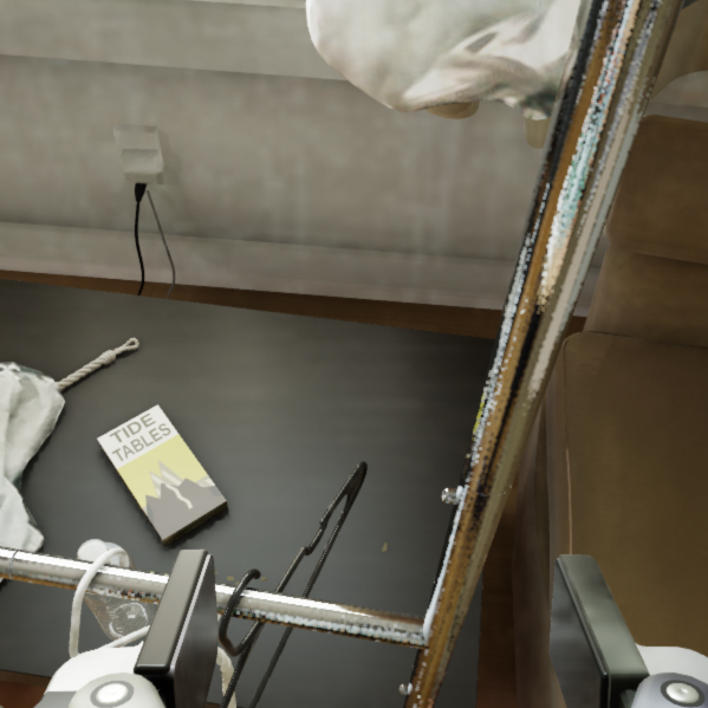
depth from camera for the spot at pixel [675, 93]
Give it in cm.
131.7 cm
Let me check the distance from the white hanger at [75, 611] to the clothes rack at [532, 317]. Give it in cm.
45.1 cm
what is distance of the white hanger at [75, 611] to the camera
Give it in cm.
62.7 cm
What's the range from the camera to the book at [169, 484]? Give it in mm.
1118 mm
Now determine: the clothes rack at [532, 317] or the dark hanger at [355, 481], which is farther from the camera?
the dark hanger
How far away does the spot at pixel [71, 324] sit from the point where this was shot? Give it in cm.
128.8 cm
